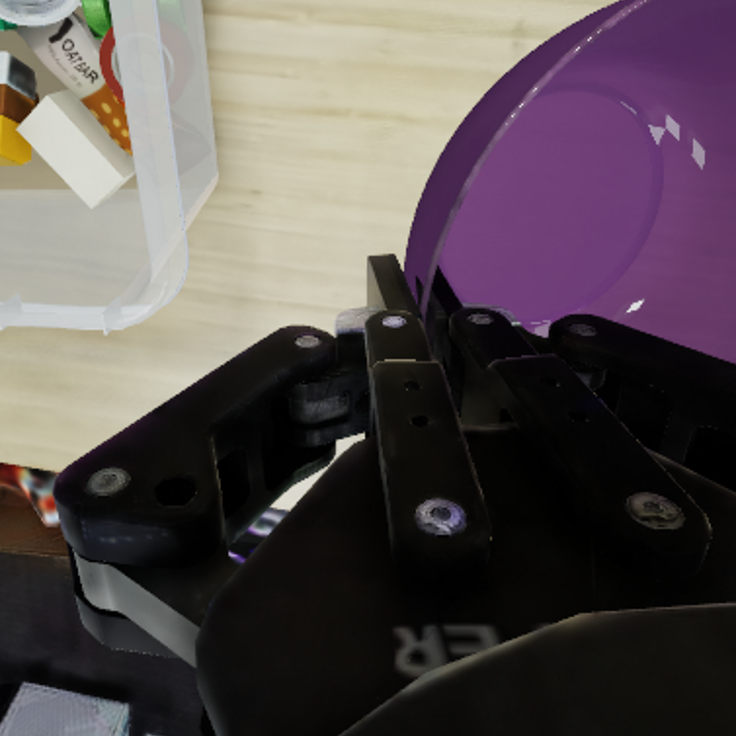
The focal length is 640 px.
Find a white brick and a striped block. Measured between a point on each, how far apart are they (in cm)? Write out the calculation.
White brick: at (81, 166), depth: about 39.1 cm
Striped block: at (0, 98), depth: about 37.7 cm
Gap in the image plane: about 5.7 cm
Depth gap = 39.1 - 37.7 = 1.4 cm
Total distance = sqrt(gap in the image plane^2 + depth gap^2) = sqrt(5.7^2 + 1.4^2) = 5.9 cm
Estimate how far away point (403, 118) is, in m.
0.385
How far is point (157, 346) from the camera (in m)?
0.483
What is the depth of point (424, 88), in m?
0.376
